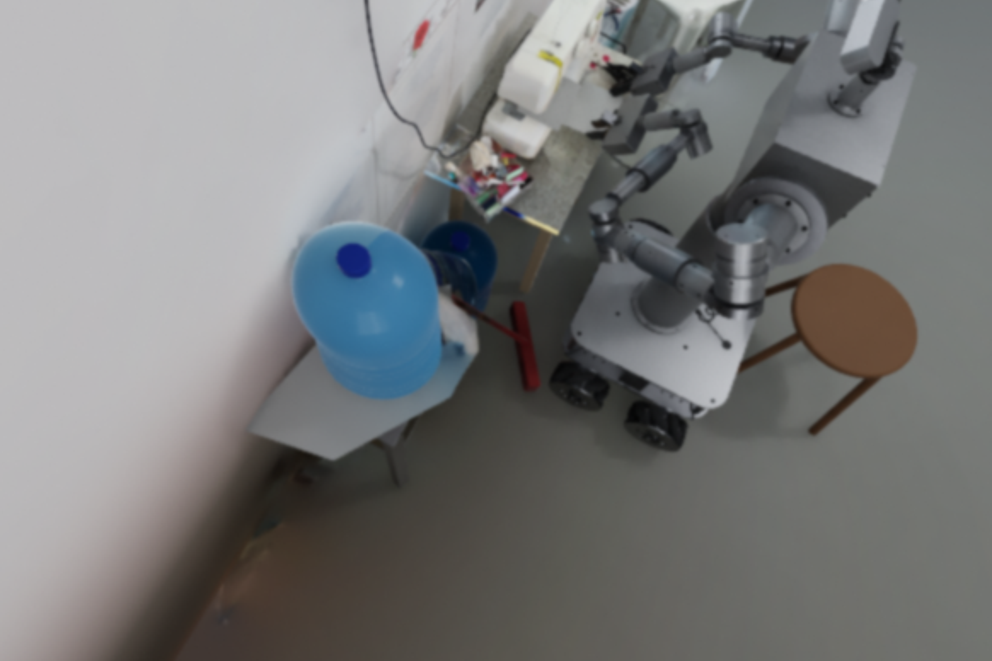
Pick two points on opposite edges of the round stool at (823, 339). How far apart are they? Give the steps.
Real size ≈ 40.9 cm
Edges: (779, 282), (865, 393)
Apparent size = √((865 − 779)² + (393 − 282)²) = 140 px
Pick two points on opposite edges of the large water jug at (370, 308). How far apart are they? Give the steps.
Real size ≈ 23.2 cm
Edges: (313, 337), (434, 277)
Apparent size = √((434 − 313)² + (337 − 277)²) = 135 px
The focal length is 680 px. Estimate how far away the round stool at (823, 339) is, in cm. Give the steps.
Distance from the camera = focal length × real size ÷ apparent size = 680 × 40.9 ÷ 140 = 198.7 cm
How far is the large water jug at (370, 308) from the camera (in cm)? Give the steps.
Distance from the camera = focal length × real size ÷ apparent size = 680 × 23.2 ÷ 135 = 116.9 cm
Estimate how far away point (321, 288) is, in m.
1.118
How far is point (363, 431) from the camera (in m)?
1.476
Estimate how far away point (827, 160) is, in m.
1.150
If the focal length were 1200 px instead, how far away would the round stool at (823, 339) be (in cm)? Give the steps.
Distance from the camera = focal length × real size ÷ apparent size = 1200 × 40.9 ÷ 140 = 350.6 cm
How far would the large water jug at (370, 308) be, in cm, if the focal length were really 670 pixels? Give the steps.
Distance from the camera = focal length × real size ÷ apparent size = 670 × 23.2 ÷ 135 = 115.1 cm
